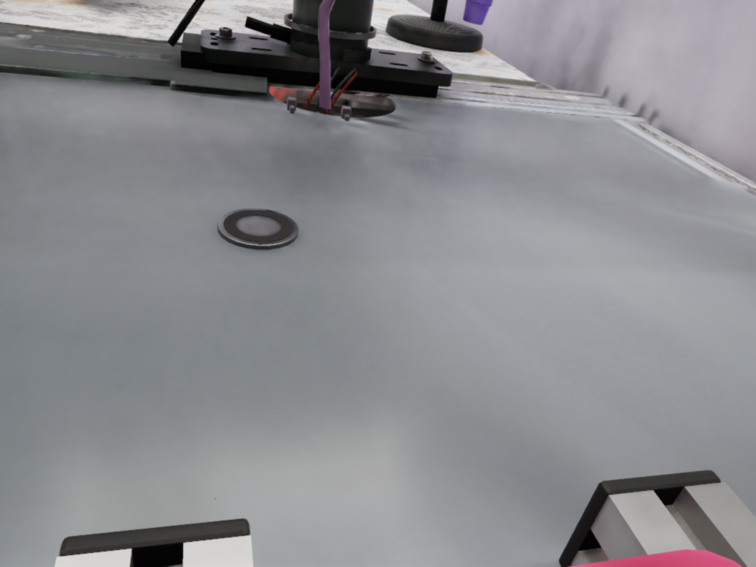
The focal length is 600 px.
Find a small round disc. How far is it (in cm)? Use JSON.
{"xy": [238, 233], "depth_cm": 24.5}
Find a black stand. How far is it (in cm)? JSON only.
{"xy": [455, 38], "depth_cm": 66.0}
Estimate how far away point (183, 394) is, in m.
0.167
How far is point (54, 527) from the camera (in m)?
0.128
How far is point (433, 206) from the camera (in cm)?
30.6
